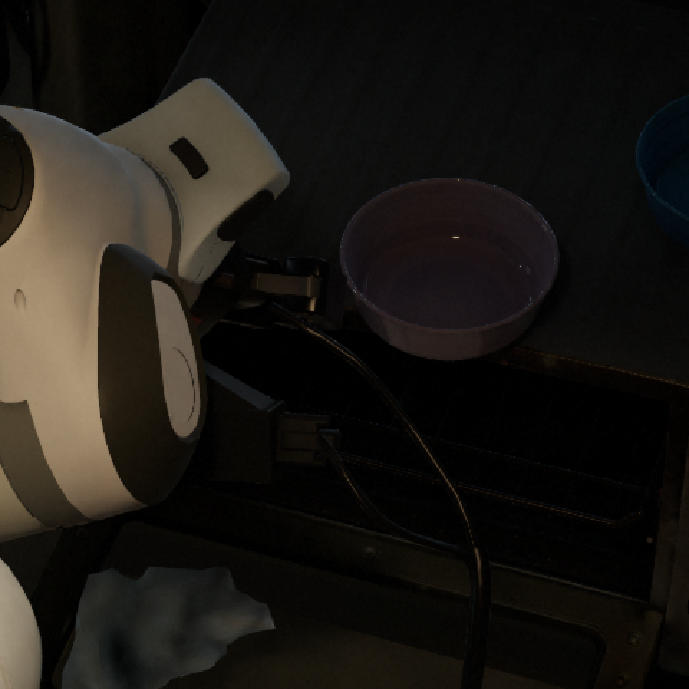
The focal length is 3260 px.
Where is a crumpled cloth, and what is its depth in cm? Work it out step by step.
Pixel: (162, 625)
Opposite edges: (74, 627), (275, 627)
Apparent size = 275 - 74 = 201 px
Real size ≈ 11.4 cm
Distance from the camera = focal length * real size / apparent size = 3260 * 11.4 / 201 = 184.9 cm
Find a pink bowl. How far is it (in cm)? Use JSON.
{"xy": [464, 254], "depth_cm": 178.2}
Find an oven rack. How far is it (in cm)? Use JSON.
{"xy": [630, 517], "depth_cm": 177.9}
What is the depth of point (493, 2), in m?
1.936
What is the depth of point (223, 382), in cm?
149.1
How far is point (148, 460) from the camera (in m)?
1.367
